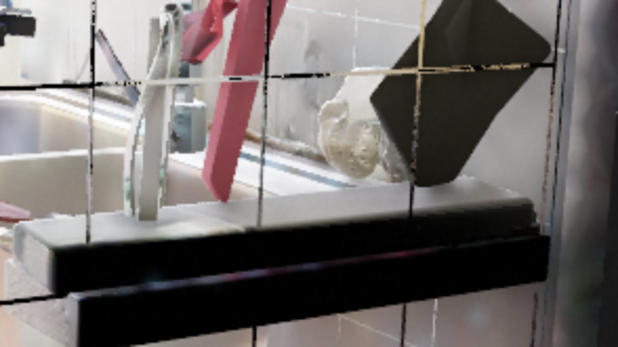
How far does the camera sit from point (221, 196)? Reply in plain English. It's 1.21 m away.
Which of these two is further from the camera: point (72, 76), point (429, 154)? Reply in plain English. Point (72, 76), by depth.
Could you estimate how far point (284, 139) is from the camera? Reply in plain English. 1.64 m, roughly.
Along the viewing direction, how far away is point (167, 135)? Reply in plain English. Looks like 1.13 m.
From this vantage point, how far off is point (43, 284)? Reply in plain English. About 1.07 m.
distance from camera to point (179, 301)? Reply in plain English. The depth is 1.12 m.
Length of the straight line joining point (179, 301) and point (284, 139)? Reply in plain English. Just about 0.55 m.
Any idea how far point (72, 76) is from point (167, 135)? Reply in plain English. It comes to 0.93 m.
